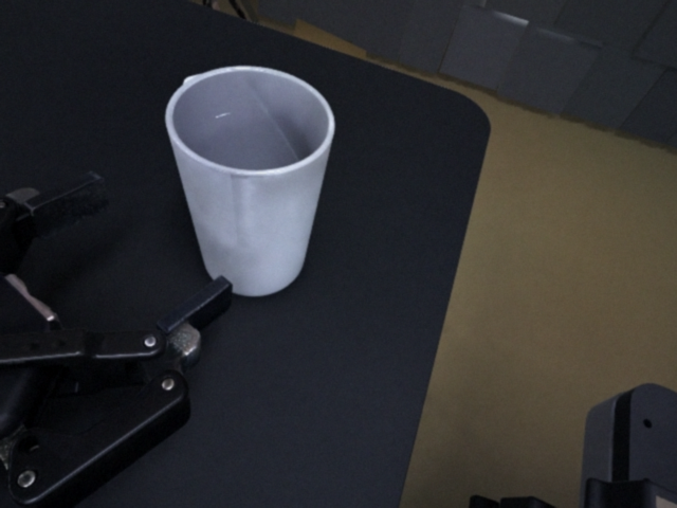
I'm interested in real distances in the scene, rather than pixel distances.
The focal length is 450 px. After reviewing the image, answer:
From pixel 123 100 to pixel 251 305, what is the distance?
0.242 meters

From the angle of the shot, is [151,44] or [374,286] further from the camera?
[151,44]

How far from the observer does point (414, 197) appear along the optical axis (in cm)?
38.6

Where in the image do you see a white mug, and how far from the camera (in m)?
(276, 131), 0.281 m

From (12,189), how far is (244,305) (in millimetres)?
198

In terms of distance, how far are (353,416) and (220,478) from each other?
82 millimetres

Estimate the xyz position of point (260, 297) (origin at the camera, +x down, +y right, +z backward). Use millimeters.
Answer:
(30, -54, -309)

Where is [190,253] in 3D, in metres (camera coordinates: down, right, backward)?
(0.000, -0.106, -0.321)

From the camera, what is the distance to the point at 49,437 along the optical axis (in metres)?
0.145

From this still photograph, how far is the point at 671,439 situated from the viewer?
228 millimetres

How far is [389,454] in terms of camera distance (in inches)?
10.29

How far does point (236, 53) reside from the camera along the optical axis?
1.548 feet

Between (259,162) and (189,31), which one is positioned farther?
(189,31)

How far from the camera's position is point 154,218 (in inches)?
13.17

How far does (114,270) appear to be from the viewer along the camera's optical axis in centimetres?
30.5

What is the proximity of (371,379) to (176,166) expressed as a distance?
231 millimetres

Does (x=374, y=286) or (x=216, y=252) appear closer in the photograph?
(x=216, y=252)

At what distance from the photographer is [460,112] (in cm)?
46.7
